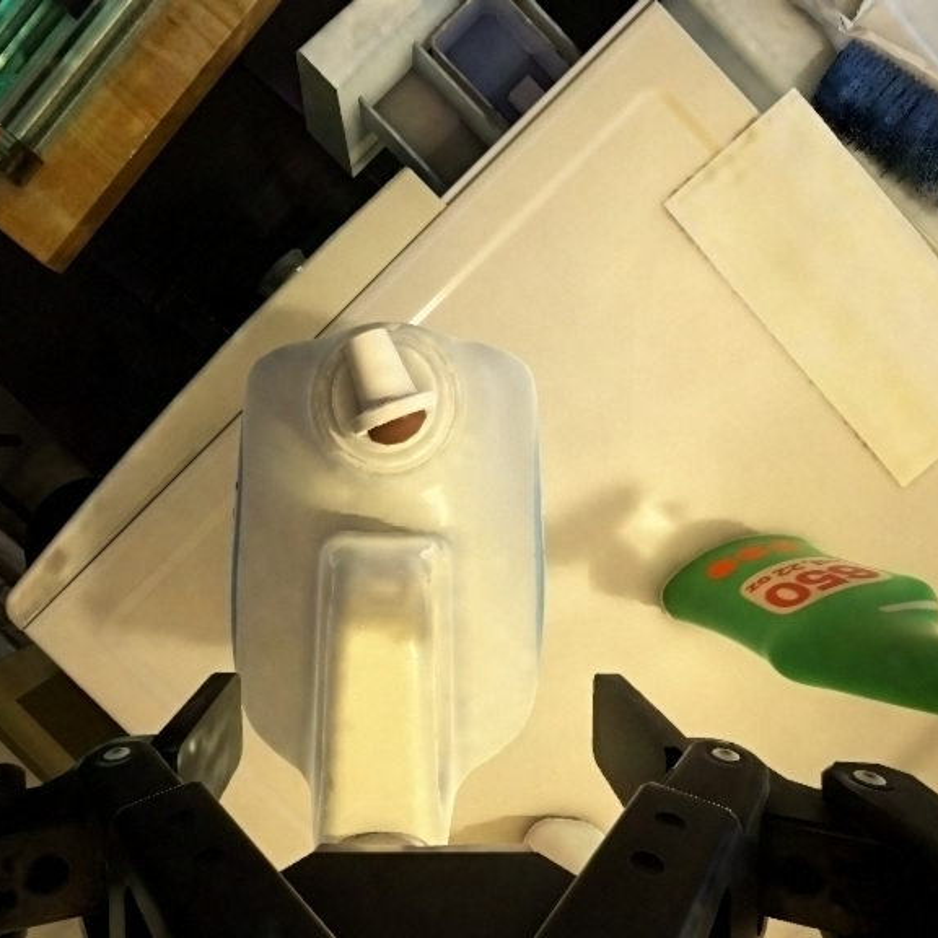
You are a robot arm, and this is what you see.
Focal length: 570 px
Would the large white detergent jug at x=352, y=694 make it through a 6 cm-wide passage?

No.

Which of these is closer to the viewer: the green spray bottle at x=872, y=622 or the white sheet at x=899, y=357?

The green spray bottle is nearer.

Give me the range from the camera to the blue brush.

The camera is 48 cm from the blue brush.

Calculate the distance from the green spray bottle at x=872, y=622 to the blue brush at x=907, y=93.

~47 cm

